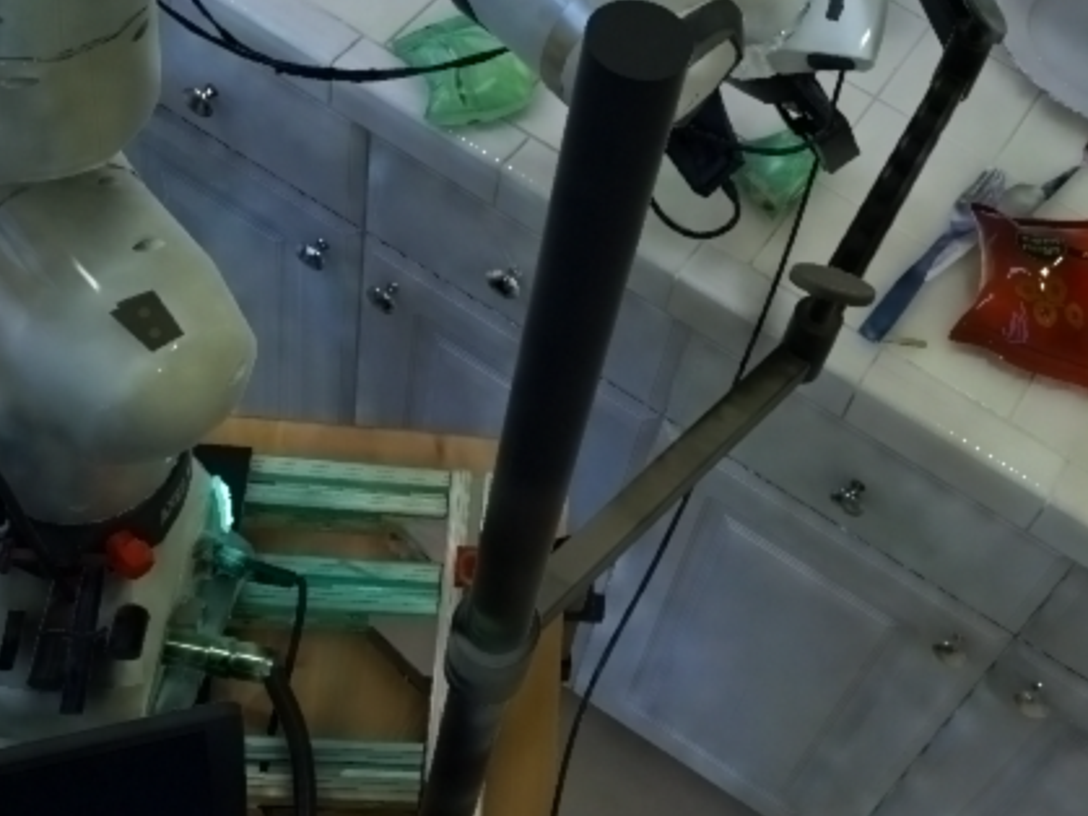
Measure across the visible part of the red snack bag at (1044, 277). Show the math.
Actual span ≈ 11.8 cm
Opposite edges: (1028, 371), (1054, 221)
Span in pixels = √((1054 - 1028)² + (371 - 221)²) = 152 px
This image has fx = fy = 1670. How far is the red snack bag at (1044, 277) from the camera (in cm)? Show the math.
Distance = focal length · actual span / span in pixels = 1670 · 11.8 / 152 = 129.6 cm
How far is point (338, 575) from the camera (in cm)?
112.1
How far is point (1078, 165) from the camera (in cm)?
137.6
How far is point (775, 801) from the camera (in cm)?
177.5
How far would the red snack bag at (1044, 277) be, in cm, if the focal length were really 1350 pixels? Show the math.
Distance = focal length · actual span / span in pixels = 1350 · 11.8 / 152 = 104.8 cm
